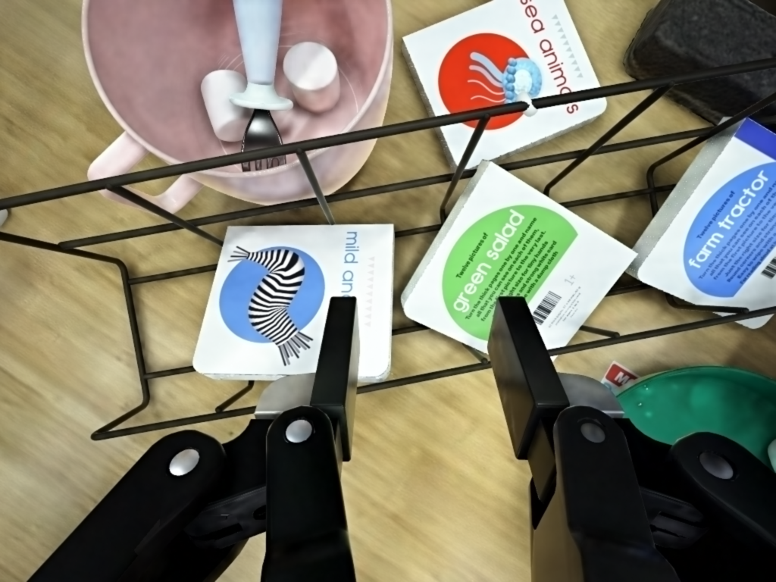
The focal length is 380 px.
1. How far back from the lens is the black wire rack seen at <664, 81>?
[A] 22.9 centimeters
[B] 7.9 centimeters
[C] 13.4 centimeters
C
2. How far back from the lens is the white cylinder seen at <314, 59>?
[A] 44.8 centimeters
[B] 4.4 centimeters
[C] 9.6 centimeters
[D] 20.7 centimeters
D
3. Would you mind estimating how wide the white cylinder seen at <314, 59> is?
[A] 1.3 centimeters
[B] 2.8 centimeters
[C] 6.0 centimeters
B
